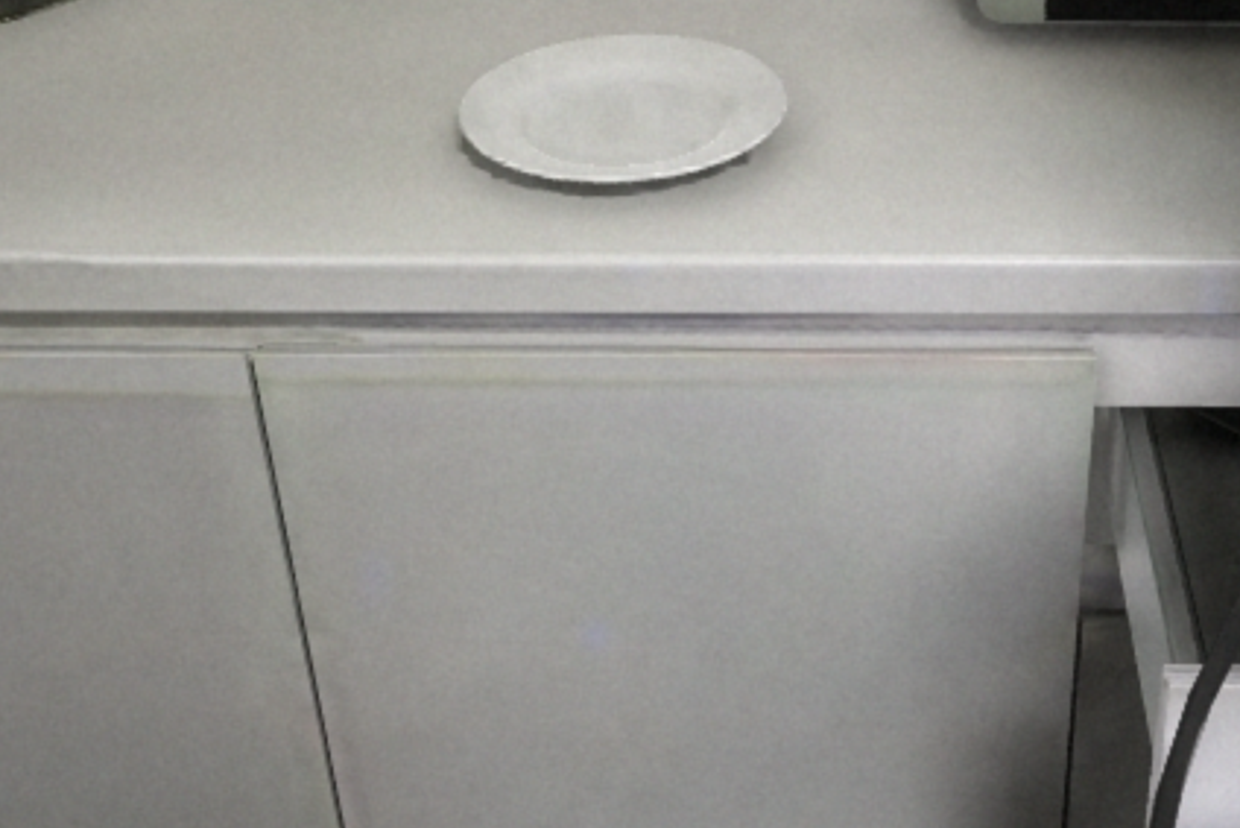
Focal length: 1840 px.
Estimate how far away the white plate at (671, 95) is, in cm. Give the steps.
Actual span ≈ 18.8 cm
Edges: (459, 108), (785, 108)
Apparent span = 785 − 459 = 326 px
Depth = focal length × actual span ÷ apparent span = 1840 × 18.8 ÷ 326 = 106.1 cm
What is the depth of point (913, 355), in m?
0.975
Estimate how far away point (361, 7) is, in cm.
123.8
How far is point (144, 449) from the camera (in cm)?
101.7
